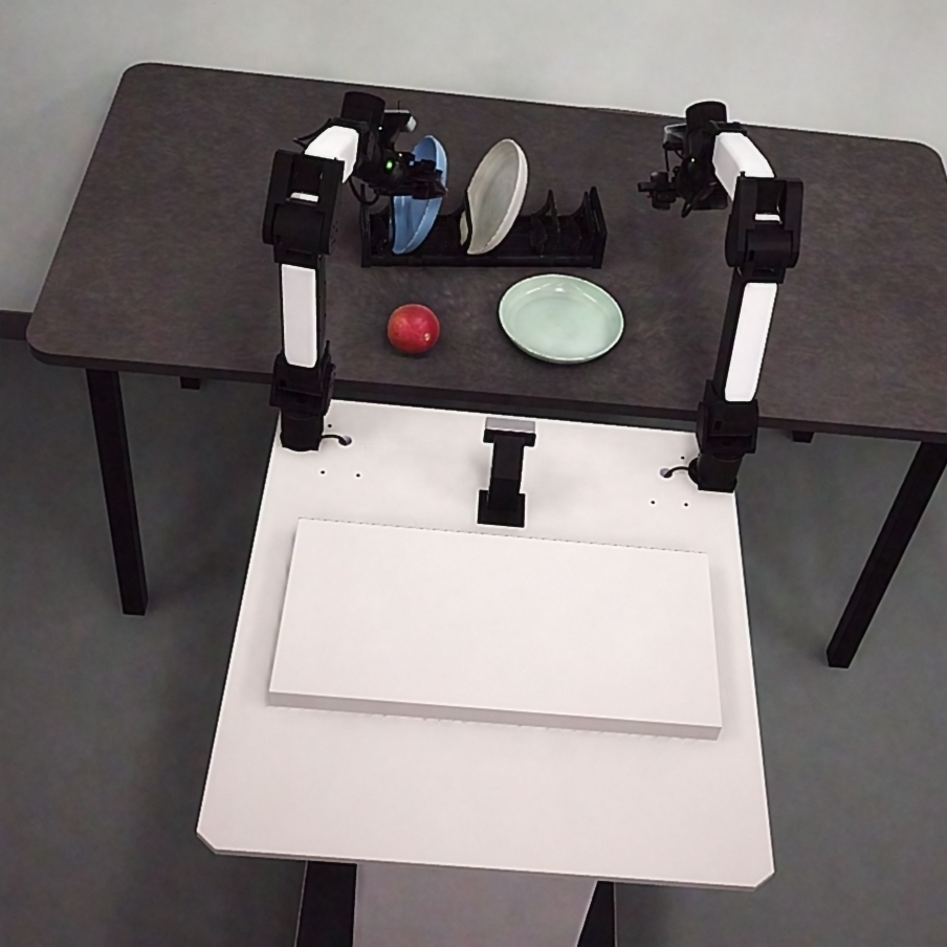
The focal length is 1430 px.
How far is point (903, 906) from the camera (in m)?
2.476
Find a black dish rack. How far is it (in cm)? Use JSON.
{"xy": [566, 235], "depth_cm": 242.7}
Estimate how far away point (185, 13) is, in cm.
258.7
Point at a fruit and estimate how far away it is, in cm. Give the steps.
Pixel: (406, 328)
Edge pixels: (387, 328), (438, 328)
Apparent size = 438 - 387 = 51 px
True size ~ 7.7 cm
Distance = focal length * true size / apparent size = 1430 * 7.7 / 51 = 215.9 cm
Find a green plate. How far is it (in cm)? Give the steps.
Pixel: (560, 325)
Edge pixels: (499, 318), (623, 318)
Apparent size = 623 - 499 = 124 px
True size ~ 19.7 cm
Distance = focal length * true size / apparent size = 1430 * 19.7 / 124 = 227.2 cm
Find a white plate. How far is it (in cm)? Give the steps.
Pixel: (496, 206)
Edge pixels: (475, 254), (513, 141)
Apparent size = sqrt((513 - 475)**2 + (254 - 141)**2) = 119 px
True size ~ 19.3 cm
Distance = focal length * true size / apparent size = 1430 * 19.3 / 119 = 231.9 cm
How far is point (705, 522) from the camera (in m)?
2.039
